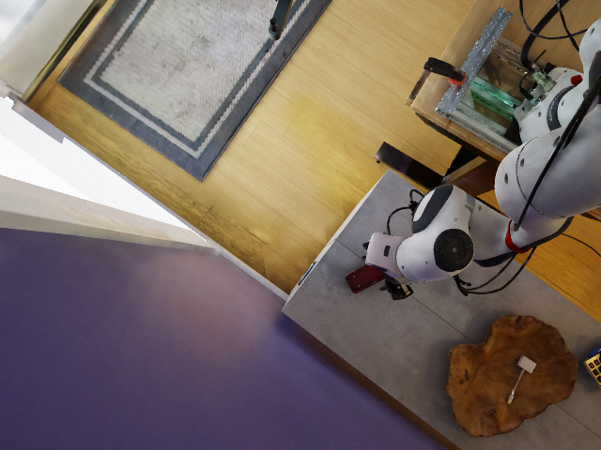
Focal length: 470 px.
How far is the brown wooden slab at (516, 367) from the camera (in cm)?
108.0
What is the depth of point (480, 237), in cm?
81.3
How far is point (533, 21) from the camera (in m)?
1.167
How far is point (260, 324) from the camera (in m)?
1.035
